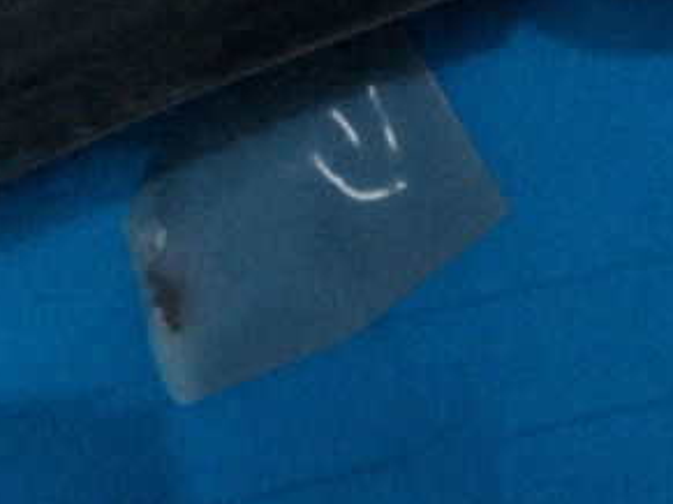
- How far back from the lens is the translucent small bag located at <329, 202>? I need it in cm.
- 9.0 centimeters
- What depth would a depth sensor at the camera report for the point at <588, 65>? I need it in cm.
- 10.0 centimeters
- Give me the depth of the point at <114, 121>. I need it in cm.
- 7.0 centimeters
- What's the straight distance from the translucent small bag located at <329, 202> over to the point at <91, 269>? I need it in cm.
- 3.5 centimeters
